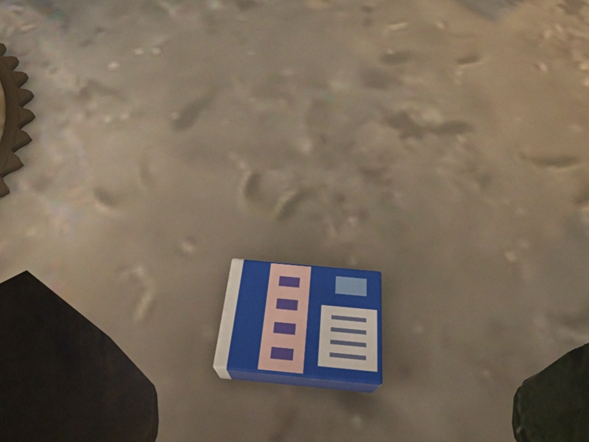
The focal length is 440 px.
Q1. How far is it, along the gripper's heading, from the fingertips to the surface at (273, 312)?
A: 6.2cm
B: 2.9cm
A1. A

Q2. If I wanted my jaws lined up with the small blue box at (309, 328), how far would I slide sideways?
A2. 0.2cm left

Q3. From the wrist cam's point of view, where is the bicycle chainring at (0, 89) relative to the gripper's aim, horizontally and vertically?
A: 15.6cm right; 7.3cm down
B: 15.6cm left; 7.3cm down
C: 15.6cm left; 7.3cm up
D: 15.6cm right; 7.3cm up
A3. C

Q4. How far apart sideways are the gripper tips and the surface at (372, 361), and in what direction?
A4. 1.9cm right

Q5. Sideways adjustment for the surface at (273, 312)?
A5. 1.5cm left

Q6. Before grasping the surface at (5, 175), what lateral and vertical alignment move is needed?
A: 13.9cm right; 3.3cm up
B: 13.9cm right; 3.3cm down
C: 13.9cm left; 3.3cm down
D: 13.9cm left; 3.3cm up
A6. D

Q7. How far to go forward till I'm level with the bicycle chainring?
A: 14.8cm
B: 7.6cm
A7. A

